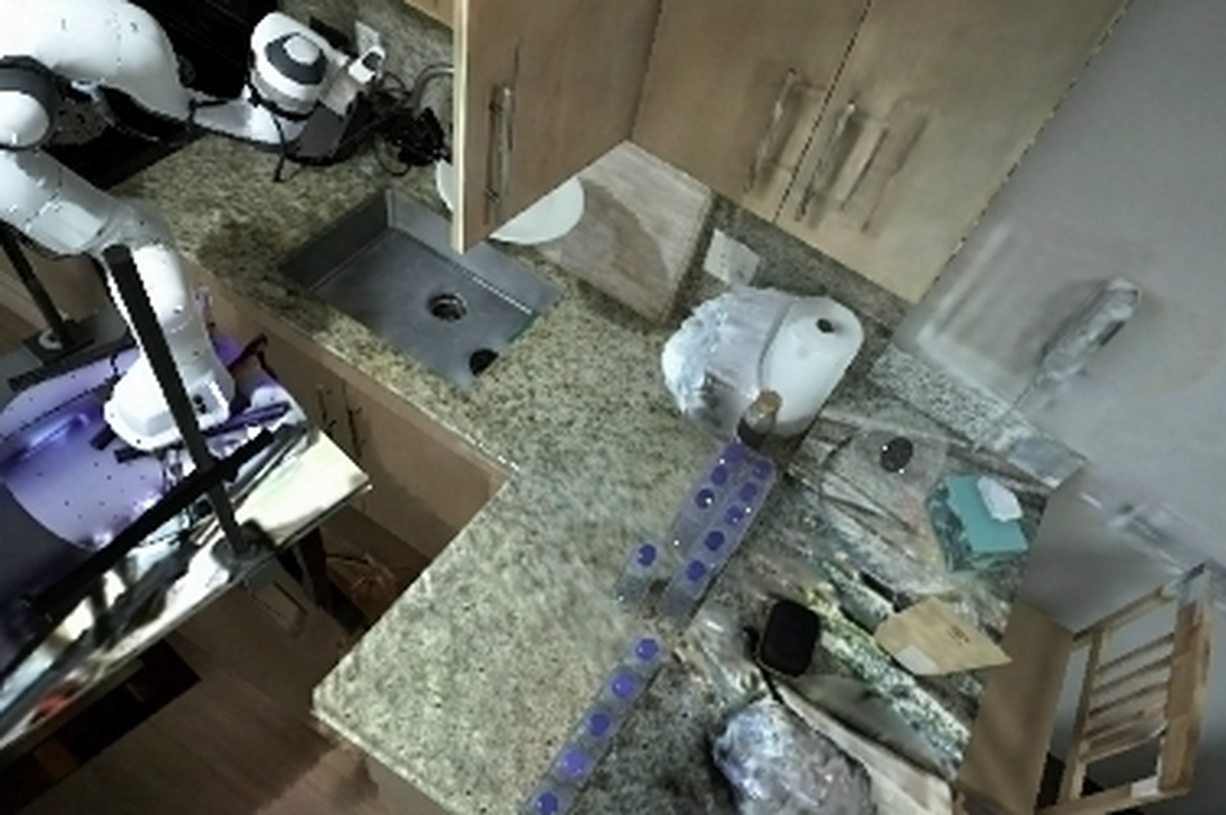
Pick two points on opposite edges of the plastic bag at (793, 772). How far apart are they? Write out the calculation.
Actual size ≈ 15.9 cm
Edge pixels: (763, 809), (826, 734)
Size in pixels = √((826 − 763)² + (809 − 734)²) = 98 px
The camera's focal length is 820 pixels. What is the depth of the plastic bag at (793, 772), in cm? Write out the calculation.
Depth = focal length × actual size / size in pixels = 820 × 15.9 / 98 = 133.0 cm
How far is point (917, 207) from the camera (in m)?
1.171
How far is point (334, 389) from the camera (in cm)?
187.8
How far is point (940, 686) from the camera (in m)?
1.476
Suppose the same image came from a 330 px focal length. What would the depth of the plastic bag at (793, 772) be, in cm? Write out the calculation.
Depth = focal length × actual size / size in pixels = 330 × 15.9 / 98 = 53.5 cm
